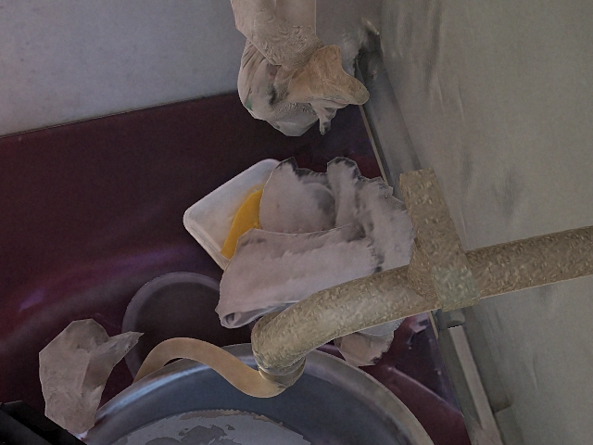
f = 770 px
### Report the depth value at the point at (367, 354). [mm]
605 mm

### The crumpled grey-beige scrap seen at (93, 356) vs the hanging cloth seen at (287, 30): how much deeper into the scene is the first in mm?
173 mm

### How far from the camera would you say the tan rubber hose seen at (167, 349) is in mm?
602 mm

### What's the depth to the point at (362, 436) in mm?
575 mm

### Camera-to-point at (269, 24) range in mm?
449 mm

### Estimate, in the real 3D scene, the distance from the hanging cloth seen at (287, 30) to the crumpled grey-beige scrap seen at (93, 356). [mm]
328 mm

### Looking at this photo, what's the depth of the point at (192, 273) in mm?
657 mm

